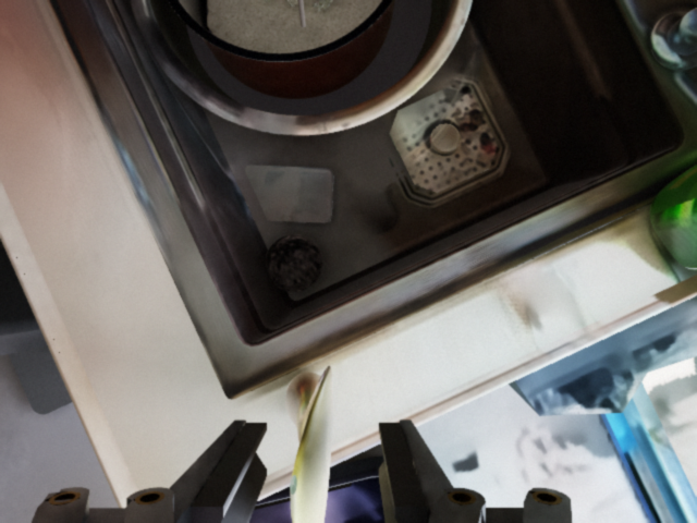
### depth of the flat grey slab at [313, 201]
22.2 in

### Determine whether the pale yellow spoon at [307, 489] is located at a distance greater than 3 in from the camera.
yes

### From where this photo was taken, how far away is the sink drain strainer at [440, 144]?
22.1 in

### Tell me the distance from the camera to the spot at [555, 214].
14.0 in

### What depth does the camera see the steel wool scourer at [294, 268] at?
20.8 in

### For the log: distance between the sink drain strainer at [440, 144] and the spot at [321, 21]?
7.5 in

